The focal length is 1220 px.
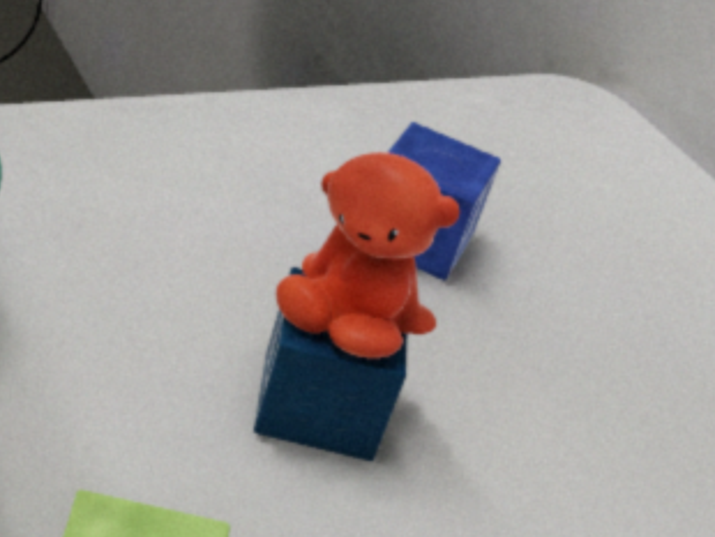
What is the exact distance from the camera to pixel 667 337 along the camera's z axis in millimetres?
668

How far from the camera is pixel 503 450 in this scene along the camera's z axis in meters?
0.567

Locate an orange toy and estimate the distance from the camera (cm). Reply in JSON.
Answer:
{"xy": [363, 263], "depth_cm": 50.0}

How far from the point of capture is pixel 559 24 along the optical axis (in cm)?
93.3

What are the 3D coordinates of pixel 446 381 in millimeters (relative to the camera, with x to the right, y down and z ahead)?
(42, 54, 593)

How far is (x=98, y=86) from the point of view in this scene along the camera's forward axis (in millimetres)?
1825

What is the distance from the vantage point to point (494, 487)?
0.547 meters

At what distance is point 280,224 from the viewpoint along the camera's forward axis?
0.658 metres

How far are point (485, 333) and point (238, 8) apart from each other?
853mm

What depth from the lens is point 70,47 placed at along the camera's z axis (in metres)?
1.917

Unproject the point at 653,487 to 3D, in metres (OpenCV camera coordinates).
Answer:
(0.134, 0.099, 0.574)

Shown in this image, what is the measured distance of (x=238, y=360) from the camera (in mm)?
566
